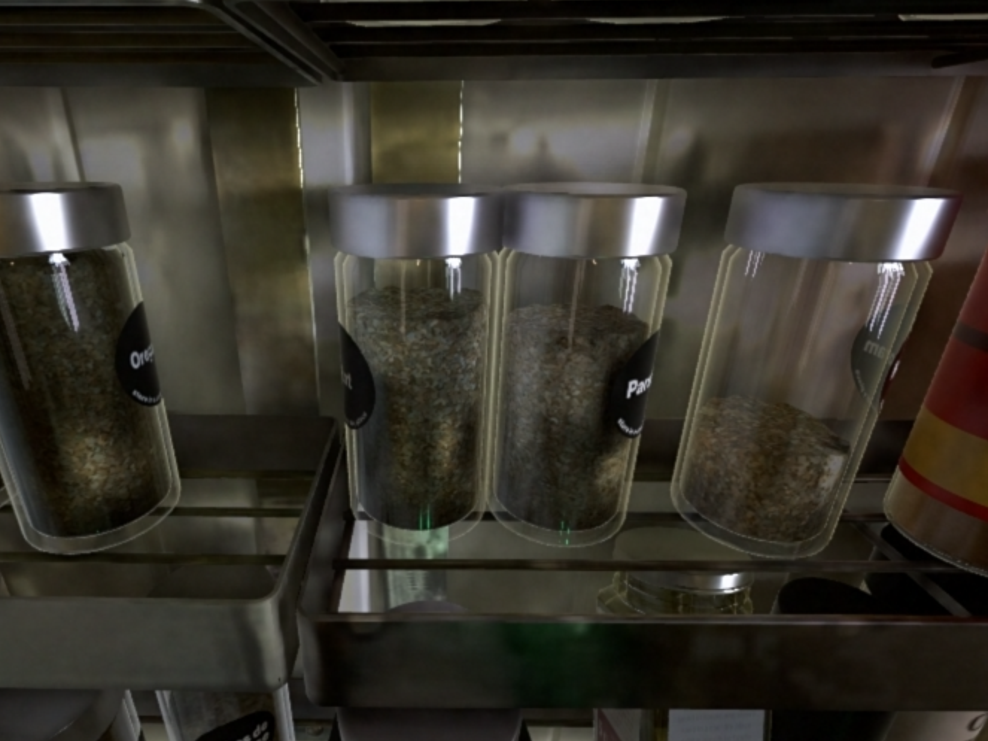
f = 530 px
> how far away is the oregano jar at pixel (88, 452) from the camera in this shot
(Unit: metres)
~0.132m
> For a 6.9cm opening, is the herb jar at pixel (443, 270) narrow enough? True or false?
true
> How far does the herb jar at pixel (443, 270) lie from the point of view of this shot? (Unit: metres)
~0.116m
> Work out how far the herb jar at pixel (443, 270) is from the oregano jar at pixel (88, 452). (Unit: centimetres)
~9.8cm
